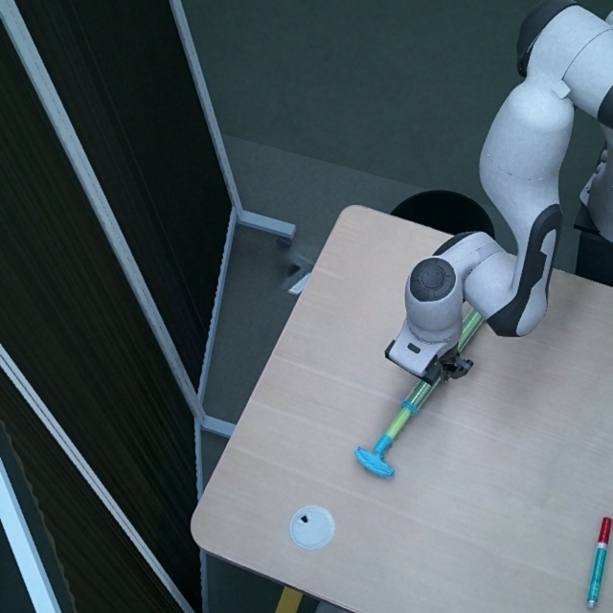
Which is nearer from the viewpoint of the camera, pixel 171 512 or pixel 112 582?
pixel 112 582

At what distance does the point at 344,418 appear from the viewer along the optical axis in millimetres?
2358

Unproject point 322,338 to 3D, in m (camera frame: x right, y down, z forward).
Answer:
(0.028, 0.056, 2.430)

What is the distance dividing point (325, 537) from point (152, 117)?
2.615 feet

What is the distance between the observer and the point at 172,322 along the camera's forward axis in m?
2.699

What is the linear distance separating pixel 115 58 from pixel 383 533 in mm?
881

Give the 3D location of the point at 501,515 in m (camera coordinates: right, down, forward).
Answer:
(0.316, 0.340, 2.252)

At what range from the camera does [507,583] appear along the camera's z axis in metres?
2.201

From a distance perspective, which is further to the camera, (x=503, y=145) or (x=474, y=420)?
(x=474, y=420)

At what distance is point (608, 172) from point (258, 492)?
0.793m

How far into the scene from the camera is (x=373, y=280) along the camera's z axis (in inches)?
97.26

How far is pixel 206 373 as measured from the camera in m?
2.983

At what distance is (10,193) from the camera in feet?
5.566

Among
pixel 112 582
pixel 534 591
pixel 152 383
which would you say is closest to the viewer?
pixel 112 582

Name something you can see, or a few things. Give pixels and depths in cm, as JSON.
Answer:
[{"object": "pale blue disc", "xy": [305, 527], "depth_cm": 227.8}]

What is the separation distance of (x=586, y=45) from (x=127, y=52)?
80.7cm

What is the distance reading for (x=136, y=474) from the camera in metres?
2.251

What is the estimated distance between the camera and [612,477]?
2259mm
